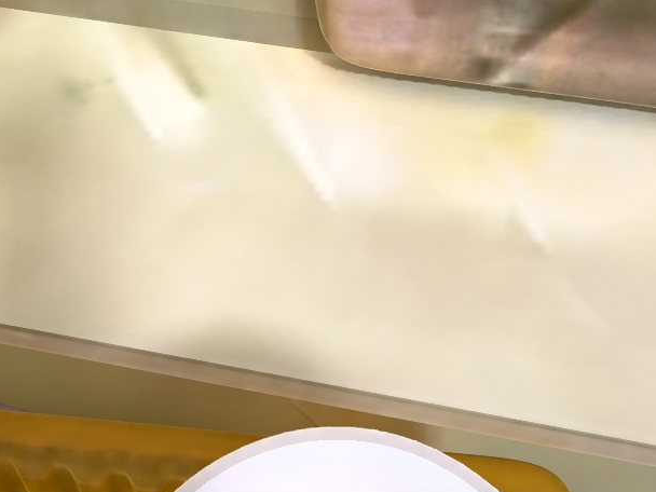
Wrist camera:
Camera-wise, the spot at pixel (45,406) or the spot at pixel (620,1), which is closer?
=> spot at pixel (620,1)
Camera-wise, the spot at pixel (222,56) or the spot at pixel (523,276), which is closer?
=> spot at pixel (523,276)
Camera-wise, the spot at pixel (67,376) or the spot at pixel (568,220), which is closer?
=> spot at pixel (568,220)
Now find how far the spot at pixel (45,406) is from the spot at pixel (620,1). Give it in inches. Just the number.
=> 8.6
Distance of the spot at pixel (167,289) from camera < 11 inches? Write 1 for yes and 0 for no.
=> 1
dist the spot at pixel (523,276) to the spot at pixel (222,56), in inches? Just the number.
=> 4.0
